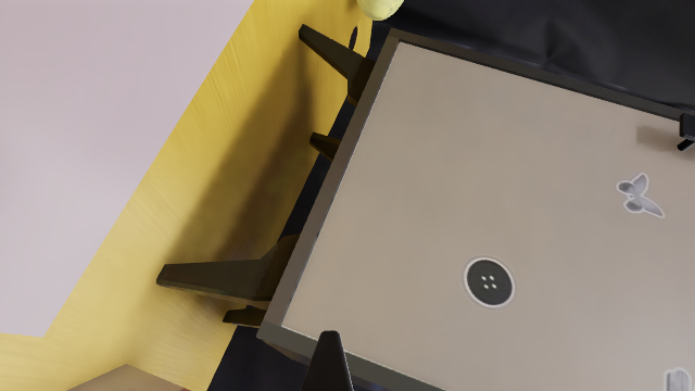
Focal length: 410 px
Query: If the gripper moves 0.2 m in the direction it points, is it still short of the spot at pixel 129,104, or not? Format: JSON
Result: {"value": false}
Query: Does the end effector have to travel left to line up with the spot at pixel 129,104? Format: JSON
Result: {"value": true}
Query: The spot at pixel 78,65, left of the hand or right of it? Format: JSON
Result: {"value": "left"}
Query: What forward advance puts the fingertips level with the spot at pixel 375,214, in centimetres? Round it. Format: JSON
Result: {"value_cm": 24}
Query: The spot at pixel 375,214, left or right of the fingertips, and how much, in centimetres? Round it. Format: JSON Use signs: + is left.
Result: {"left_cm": -3}
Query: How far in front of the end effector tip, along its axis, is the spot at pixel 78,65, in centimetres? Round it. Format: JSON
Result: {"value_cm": 9}
